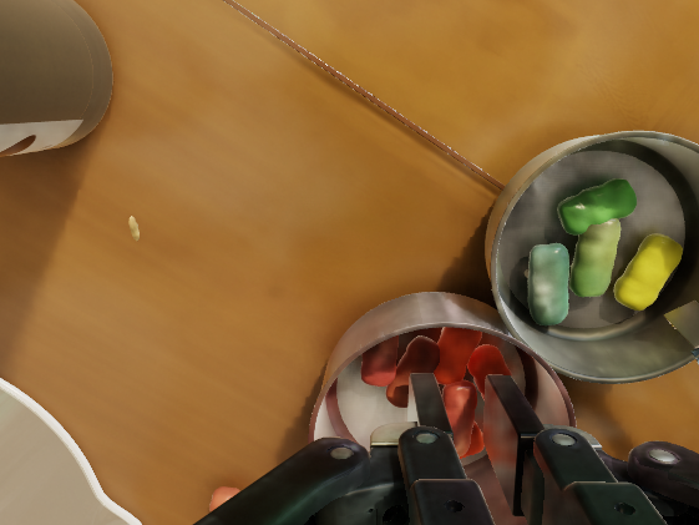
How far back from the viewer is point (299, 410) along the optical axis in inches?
7.35

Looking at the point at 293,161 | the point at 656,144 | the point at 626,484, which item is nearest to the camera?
the point at 626,484

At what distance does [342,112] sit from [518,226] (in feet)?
0.199

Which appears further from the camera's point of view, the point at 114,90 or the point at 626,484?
the point at 114,90

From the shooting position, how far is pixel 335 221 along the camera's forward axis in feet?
0.555

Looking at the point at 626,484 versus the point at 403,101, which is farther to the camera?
the point at 403,101

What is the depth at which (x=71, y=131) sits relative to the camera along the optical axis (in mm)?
150

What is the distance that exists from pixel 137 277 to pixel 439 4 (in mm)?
118

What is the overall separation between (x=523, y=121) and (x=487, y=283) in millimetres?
48

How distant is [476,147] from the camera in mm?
162

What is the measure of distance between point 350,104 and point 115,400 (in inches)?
4.79

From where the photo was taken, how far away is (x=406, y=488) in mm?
105

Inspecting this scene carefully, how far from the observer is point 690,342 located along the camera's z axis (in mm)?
144

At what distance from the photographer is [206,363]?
0.601 ft

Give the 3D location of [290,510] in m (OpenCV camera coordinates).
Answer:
(-0.010, 0.042, 0.097)

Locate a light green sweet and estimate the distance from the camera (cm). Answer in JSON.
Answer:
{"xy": [594, 247], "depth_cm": 15.7}

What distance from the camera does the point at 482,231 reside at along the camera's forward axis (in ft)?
0.552

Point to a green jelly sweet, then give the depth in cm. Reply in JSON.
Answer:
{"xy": [601, 198], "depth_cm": 15.4}

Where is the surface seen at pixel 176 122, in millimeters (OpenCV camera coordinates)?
(-49, -39, 163)
